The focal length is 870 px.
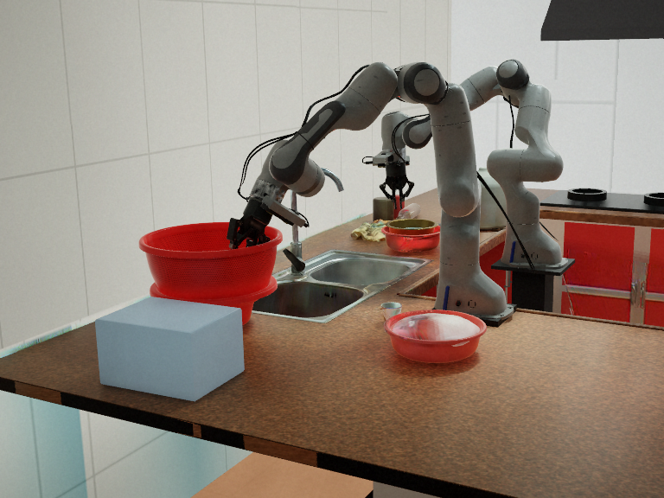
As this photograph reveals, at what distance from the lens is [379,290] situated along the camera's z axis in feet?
8.90

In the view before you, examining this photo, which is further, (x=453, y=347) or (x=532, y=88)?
(x=532, y=88)

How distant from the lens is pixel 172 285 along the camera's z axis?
2.27 meters

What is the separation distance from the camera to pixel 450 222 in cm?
242.0

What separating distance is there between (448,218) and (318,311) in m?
0.67

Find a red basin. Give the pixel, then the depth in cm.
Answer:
(421,246), 316.7 cm

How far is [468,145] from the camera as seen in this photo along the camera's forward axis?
232.2 cm

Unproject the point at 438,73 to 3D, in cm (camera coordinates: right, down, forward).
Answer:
(27.5, -45.3, 222.9)

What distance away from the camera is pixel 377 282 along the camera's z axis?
316.0 centimetres

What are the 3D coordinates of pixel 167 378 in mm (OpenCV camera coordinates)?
(-361, 284, 1900)

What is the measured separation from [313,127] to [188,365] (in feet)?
2.34

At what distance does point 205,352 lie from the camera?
1899 mm

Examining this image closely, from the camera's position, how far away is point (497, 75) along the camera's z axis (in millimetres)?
2986

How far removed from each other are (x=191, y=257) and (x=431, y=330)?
63.1cm

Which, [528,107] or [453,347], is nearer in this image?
[453,347]

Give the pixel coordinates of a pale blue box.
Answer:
(180, 340)

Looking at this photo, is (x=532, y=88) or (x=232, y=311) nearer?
(x=232, y=311)

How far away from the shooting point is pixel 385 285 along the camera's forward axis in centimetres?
275.9

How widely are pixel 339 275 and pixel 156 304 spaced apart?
119.8 centimetres

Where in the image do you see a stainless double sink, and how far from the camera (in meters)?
(358,277), 3.185 meters
